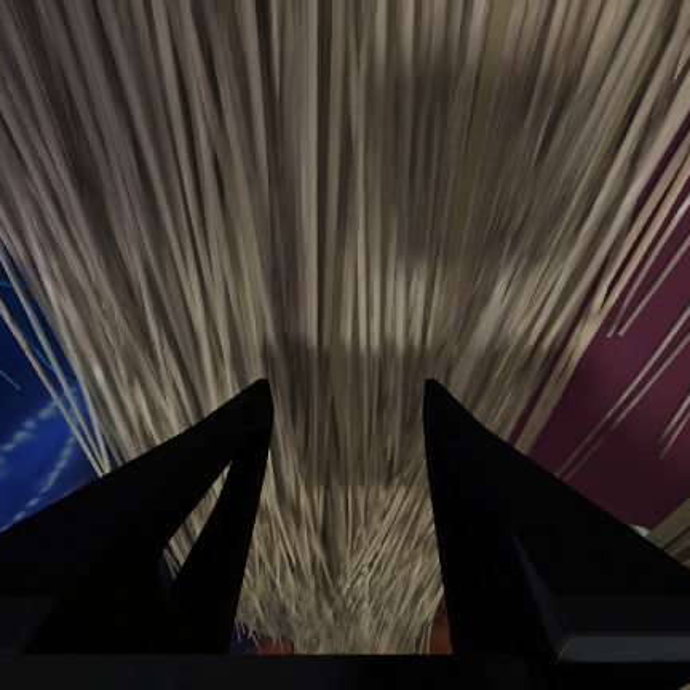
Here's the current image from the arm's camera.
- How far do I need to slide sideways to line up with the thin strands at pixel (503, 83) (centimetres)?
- right by 3 centimetres
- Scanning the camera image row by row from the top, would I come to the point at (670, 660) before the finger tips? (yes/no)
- no
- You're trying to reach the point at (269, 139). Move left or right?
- left
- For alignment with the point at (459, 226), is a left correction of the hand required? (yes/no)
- no
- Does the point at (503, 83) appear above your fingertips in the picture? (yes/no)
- yes
